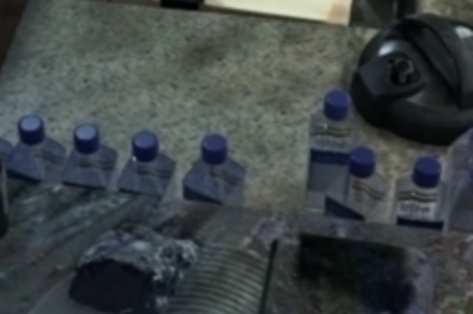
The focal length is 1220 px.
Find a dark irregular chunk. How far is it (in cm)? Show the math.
Location: (152, 260)
Endpoints: (81, 256), (178, 286)
Span in the image = sqrt((178 - 81)**2 + (286 - 256)**2) = 102 px
Real span ~ 11.2 cm
Depth = focal length * real span / span in the image = 1220 * 11.2 / 102 = 134.0 cm
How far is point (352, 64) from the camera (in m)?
1.73
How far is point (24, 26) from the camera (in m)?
1.81
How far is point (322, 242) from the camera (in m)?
1.30
